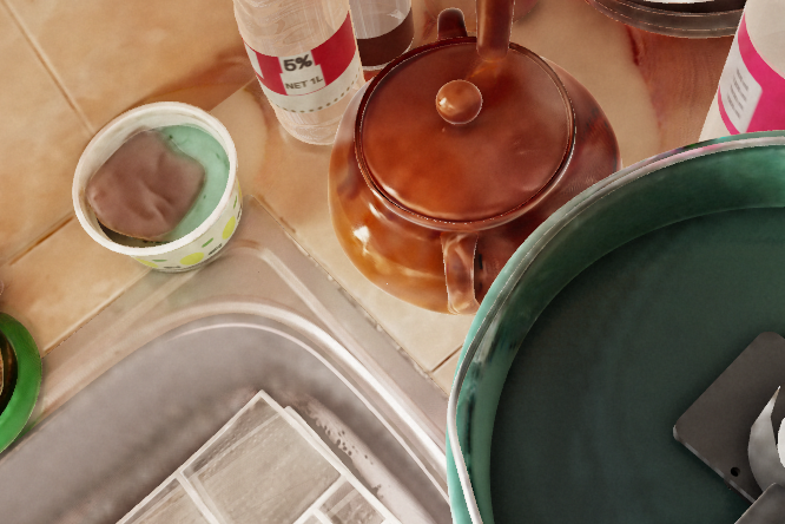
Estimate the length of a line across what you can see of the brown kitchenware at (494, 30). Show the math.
Real size ≈ 2.3 cm
Opposite edges: (476, 30), (511, 30)
Size in pixels = 511 - 476 = 35 px
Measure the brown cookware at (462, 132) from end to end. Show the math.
Real size ≈ 13.6 cm
Opposite edges: (360, 132), (569, 132)
Size in pixels = 569 - 360 = 209 px
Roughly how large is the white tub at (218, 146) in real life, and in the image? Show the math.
Real size ≈ 13.1 cm
Opposite edges: (145, 105), (167, 270)
Size in pixels = √((167 - 145)² + (270 - 105)²) = 166 px
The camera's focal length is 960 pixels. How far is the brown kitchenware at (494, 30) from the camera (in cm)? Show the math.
Distance from the camera = focal length × real size / size in pixels = 960 × 2.3 / 35 = 63.1 cm
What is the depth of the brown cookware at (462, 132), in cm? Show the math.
Distance from the camera = focal length × real size / size in pixels = 960 × 13.6 / 209 = 62.5 cm
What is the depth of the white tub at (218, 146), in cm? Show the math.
Distance from the camera = focal length × real size / size in pixels = 960 × 13.1 / 166 = 75.8 cm
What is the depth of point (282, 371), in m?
0.822
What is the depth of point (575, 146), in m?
0.629
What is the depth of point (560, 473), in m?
0.426
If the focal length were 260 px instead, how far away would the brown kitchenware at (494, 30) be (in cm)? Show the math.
Distance from the camera = focal length × real size / size in pixels = 260 × 2.3 / 35 = 17.1 cm
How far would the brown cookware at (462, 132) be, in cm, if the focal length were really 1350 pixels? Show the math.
Distance from the camera = focal length × real size / size in pixels = 1350 × 13.6 / 209 = 87.8 cm
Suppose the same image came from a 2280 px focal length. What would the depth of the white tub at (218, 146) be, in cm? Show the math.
Distance from the camera = focal length × real size / size in pixels = 2280 × 13.1 / 166 = 179.9 cm
